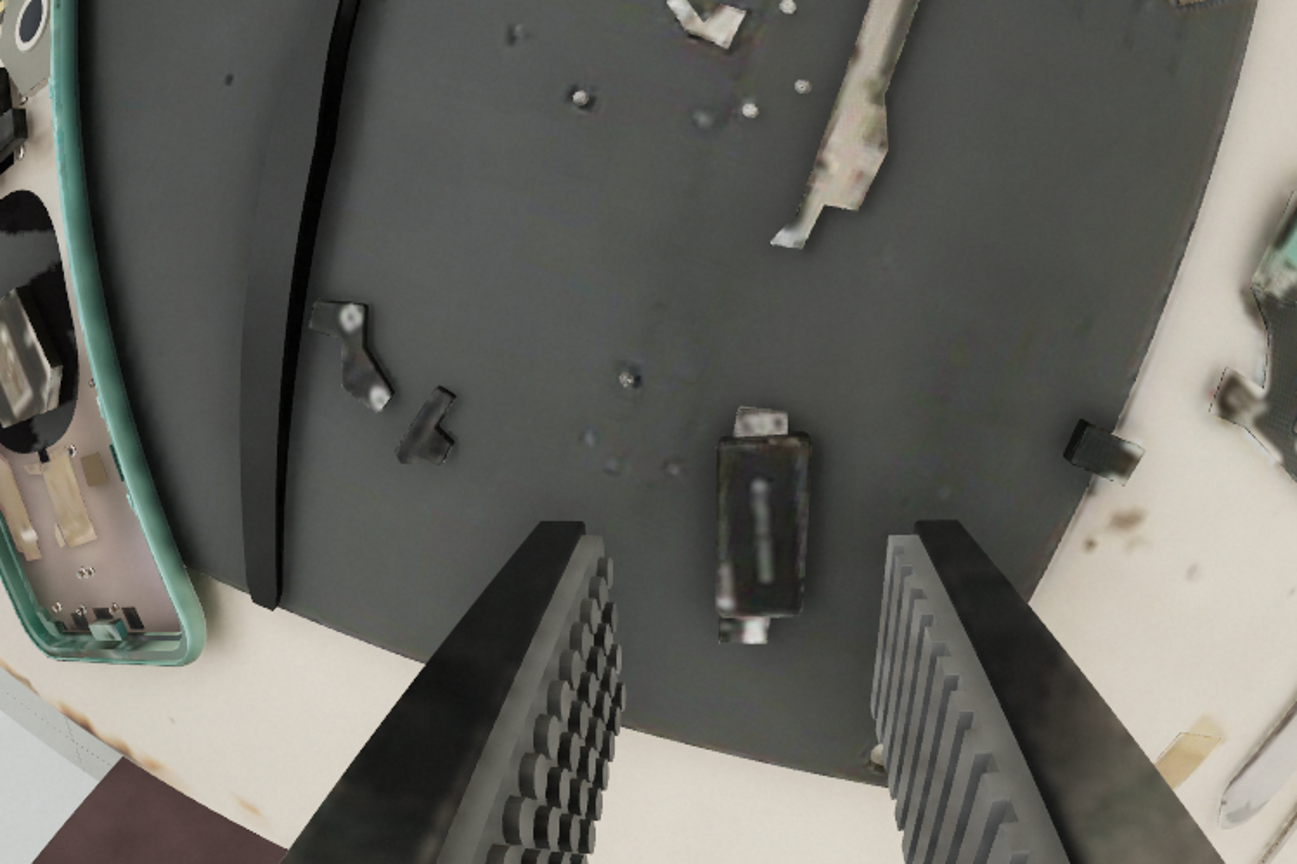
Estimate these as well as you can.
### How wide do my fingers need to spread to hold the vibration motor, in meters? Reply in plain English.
Close to 0.012 m.

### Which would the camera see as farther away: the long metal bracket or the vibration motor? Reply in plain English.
The vibration motor is the farther one.

